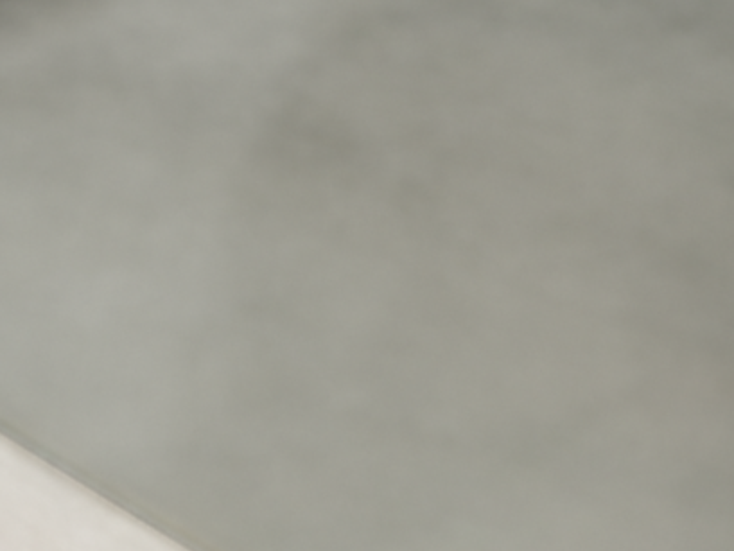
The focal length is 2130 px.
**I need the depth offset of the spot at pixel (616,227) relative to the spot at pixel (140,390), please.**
0.051 metres

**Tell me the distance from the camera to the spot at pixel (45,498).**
0.279 metres

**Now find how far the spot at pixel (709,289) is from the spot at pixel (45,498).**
0.111 metres

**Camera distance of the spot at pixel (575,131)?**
0.359 metres

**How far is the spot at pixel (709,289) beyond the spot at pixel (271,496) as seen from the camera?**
0.054 metres

